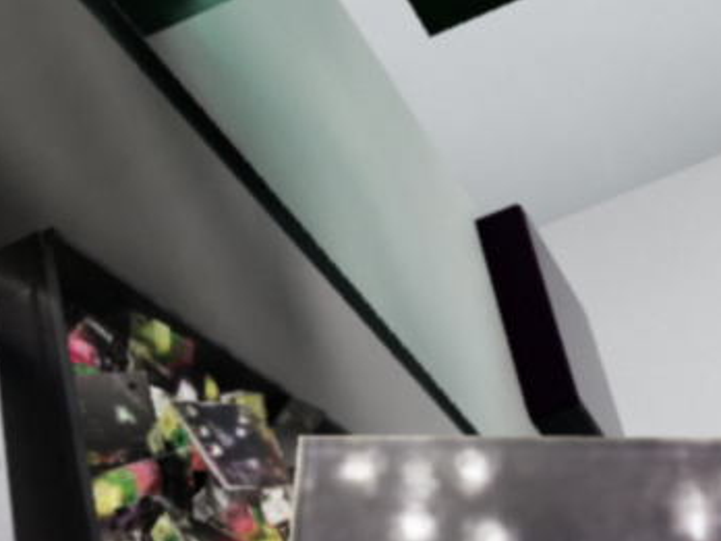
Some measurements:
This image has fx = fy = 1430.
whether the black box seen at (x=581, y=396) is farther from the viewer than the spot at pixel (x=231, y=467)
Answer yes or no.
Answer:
yes
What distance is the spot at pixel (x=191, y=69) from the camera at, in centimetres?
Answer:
76.7 centimetres
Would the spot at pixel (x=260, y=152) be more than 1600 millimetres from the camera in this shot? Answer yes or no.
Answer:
no
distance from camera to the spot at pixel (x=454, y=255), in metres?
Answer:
1.260 metres
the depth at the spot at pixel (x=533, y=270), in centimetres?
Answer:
136.8 centimetres
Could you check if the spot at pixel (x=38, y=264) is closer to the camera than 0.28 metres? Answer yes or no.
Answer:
no
